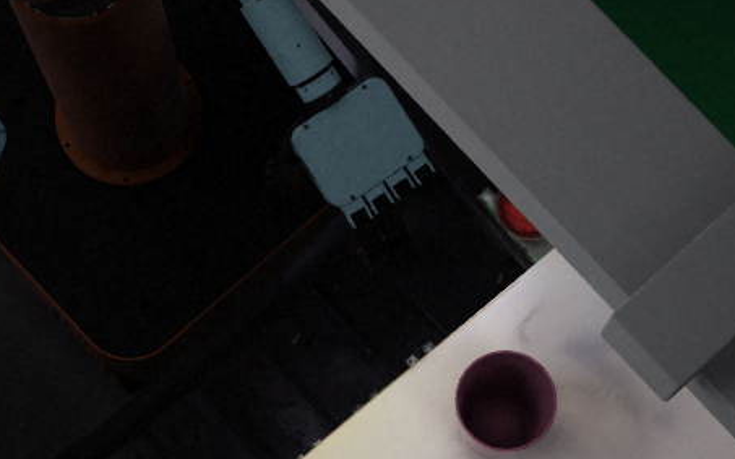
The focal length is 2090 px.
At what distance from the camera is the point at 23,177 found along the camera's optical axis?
106.28 inches

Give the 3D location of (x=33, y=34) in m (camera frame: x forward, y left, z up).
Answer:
(2.219, 0.355, 0.207)

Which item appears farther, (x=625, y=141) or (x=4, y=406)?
(x=4, y=406)

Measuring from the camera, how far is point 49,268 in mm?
2671

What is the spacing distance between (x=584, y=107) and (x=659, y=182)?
0.148 ft

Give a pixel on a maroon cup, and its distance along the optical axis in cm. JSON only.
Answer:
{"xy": [515, 381], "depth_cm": 158.6}

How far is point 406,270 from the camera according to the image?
2168 mm

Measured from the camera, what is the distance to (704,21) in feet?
7.35

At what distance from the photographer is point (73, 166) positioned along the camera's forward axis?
270.4cm

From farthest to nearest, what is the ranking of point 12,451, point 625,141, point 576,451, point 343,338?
1. point 12,451
2. point 343,338
3. point 576,451
4. point 625,141

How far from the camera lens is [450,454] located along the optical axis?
160.3cm

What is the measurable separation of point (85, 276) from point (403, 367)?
2.314 feet

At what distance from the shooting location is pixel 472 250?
217.3cm

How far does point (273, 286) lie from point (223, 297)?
51.0cm

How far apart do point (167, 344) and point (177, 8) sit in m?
0.45

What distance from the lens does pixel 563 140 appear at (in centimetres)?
89.0

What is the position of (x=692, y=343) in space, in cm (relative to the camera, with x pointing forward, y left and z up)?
(82.9, -12.9, -4.5)

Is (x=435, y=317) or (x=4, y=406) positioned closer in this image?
(x=435, y=317)
